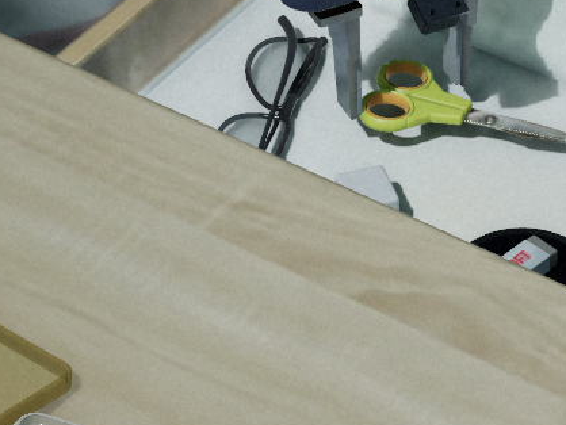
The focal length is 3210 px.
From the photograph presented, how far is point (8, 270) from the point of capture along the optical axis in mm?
1700

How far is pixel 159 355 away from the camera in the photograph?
5.403 feet

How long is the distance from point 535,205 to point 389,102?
0.366ft

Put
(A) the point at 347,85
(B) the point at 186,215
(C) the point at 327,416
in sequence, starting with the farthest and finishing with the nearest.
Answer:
1. (A) the point at 347,85
2. (B) the point at 186,215
3. (C) the point at 327,416

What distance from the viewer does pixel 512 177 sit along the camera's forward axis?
1.882 metres

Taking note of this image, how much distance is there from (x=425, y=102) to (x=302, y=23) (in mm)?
137

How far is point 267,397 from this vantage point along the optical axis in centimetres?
162.1

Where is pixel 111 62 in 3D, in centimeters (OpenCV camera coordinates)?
(-10.2, -8.9, 190.4)

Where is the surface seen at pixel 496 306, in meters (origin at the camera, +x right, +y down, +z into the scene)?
(0.111, 0.049, 1.666)

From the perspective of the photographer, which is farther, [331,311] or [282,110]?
[282,110]

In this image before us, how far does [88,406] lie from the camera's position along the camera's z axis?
5.317 ft

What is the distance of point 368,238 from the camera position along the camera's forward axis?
170.8cm

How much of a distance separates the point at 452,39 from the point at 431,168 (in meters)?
0.077

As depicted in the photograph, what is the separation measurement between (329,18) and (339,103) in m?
0.092

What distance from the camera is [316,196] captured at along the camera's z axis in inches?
68.32

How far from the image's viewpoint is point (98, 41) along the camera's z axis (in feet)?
6.188

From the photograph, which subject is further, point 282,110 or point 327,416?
point 282,110
